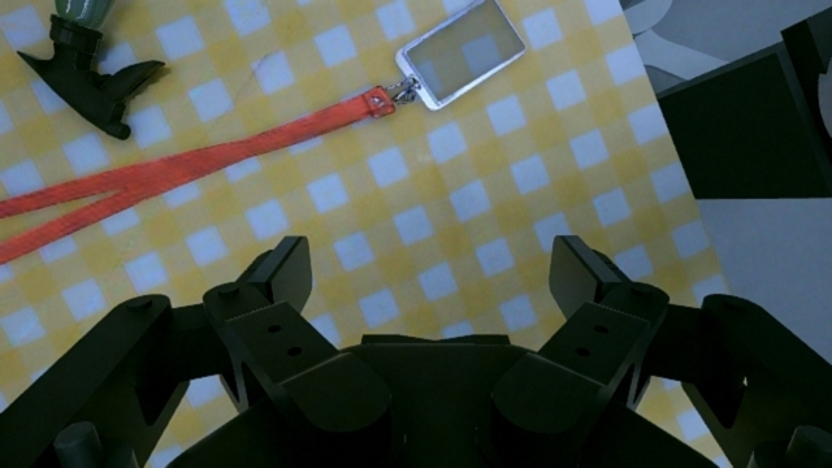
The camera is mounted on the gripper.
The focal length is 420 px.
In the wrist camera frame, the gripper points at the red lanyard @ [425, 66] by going up.
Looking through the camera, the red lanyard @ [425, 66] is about 13.6 inches away.
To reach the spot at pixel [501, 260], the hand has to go right.
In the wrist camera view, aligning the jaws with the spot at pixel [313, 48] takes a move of 3.6 inches left and 3.2 inches up.
